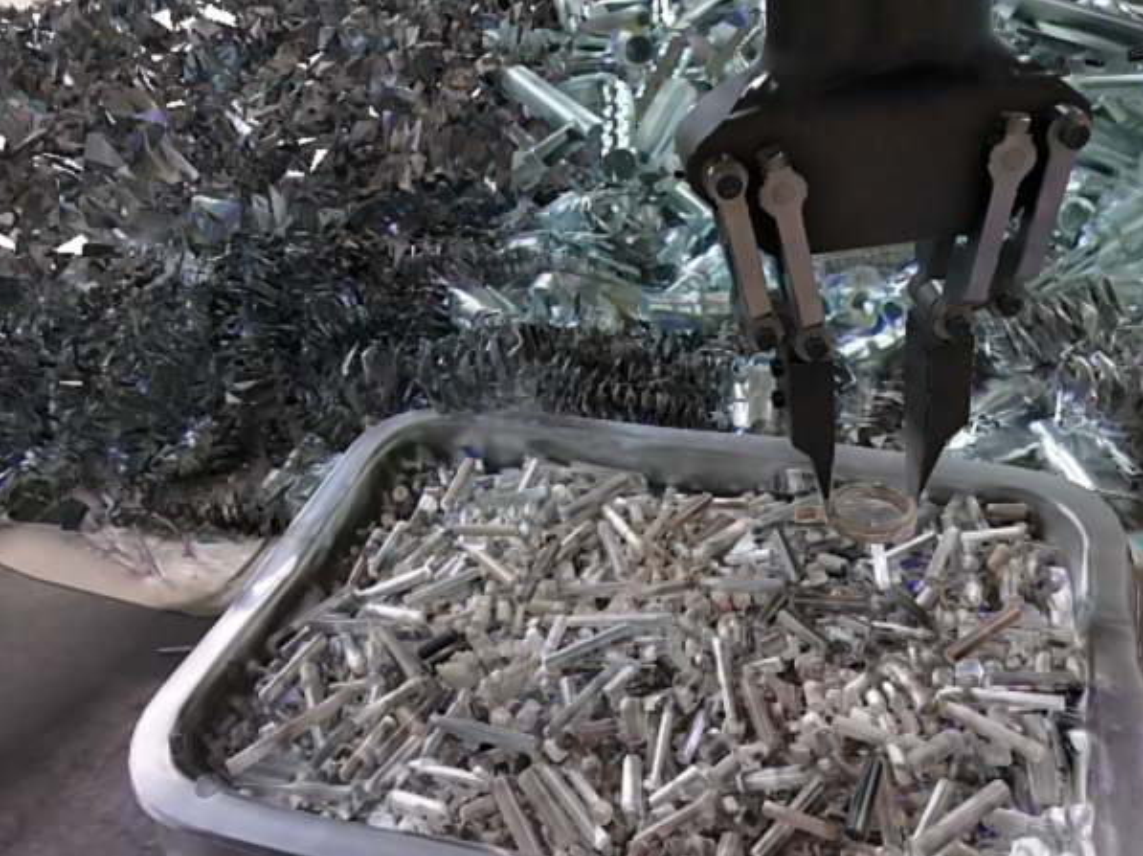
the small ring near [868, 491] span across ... 2.3 cm.
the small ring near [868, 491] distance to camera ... 31.6 cm.
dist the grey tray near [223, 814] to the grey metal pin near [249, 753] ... 1.8 cm.
